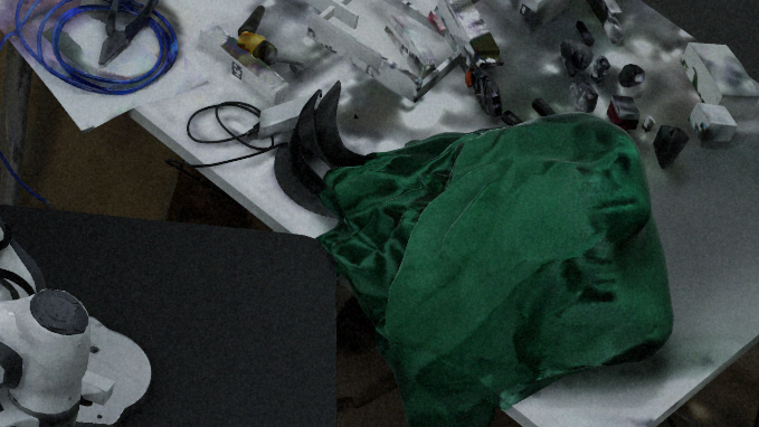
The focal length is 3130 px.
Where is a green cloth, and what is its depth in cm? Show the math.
Location: (541, 197)
Opposite edges: (374, 334), (651, 209)
Size in pixels = √((651 - 374)² + (334 - 209)²) = 304 px
Actual size ≈ 42.1 cm
Depth = focal length · actual size / size in pixels = 3130 · 42.1 / 304 = 433.5 cm
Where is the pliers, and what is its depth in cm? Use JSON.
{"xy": [114, 43], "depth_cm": 464.2}
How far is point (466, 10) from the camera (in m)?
4.74
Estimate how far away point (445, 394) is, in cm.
433.5
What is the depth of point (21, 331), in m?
3.59
